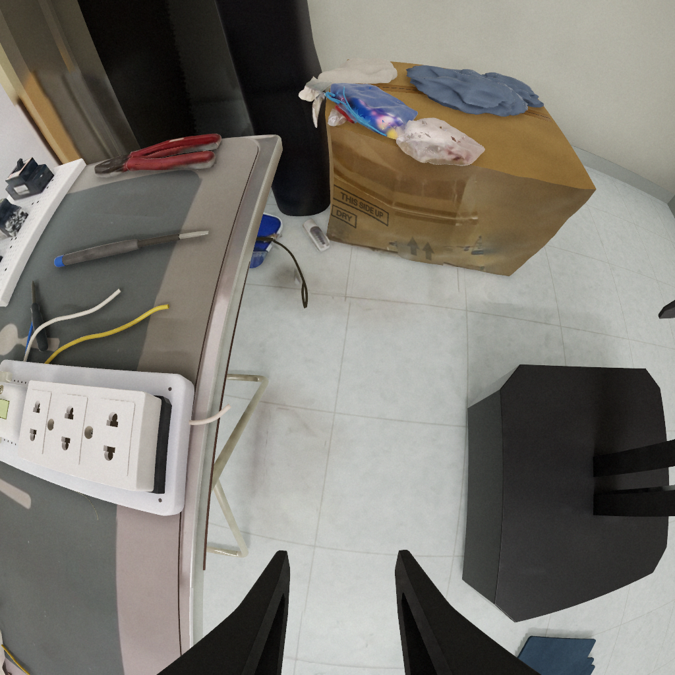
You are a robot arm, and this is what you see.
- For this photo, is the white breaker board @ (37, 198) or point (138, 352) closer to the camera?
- Point (138, 352).
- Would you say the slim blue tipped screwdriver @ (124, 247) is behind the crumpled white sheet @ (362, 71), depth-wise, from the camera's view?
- No.
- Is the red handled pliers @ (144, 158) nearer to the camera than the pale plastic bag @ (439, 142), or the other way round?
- The red handled pliers.
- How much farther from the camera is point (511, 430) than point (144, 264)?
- Roughly 373 mm.
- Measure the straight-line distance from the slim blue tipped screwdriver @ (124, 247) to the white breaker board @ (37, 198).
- Roughly 252 mm.
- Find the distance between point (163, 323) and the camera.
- Roughly 236 mm.
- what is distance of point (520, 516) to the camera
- Roughly 557 mm.
